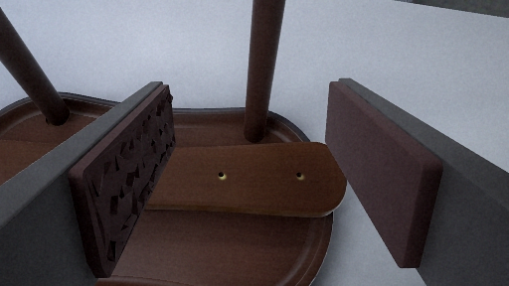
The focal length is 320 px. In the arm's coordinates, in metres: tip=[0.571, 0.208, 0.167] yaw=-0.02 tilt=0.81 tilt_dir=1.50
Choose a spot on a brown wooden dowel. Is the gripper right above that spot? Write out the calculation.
Brown wooden dowel: at (268, 25)
Going straight down, the gripper lands at: (243, 195)
Error right in the image: about 0.011 m
Error up in the image: about 0.061 m
Image right, in the arm's axes = (cos(yaw), sin(yaw)) = (cos(-0.02), sin(-0.02)) = (1.000, -0.020)
Image up, in the arm's axes = (-sin(yaw), cos(yaw)) = (0.020, 1.000)
Move = error right * image right + error up * image up = 0.011 * (1.000, -0.020) + 0.061 * (0.020, 1.000) = (0.012, 0.061) m
New position = tip + move = (0.571, 0.208) + (0.012, 0.061) = (0.583, 0.269) m
Length of the move = sqrt(0.012^2 + 0.061^2) = 0.062 m
Lined up (within 0.02 m)? 0.062 >= 0.02, so no
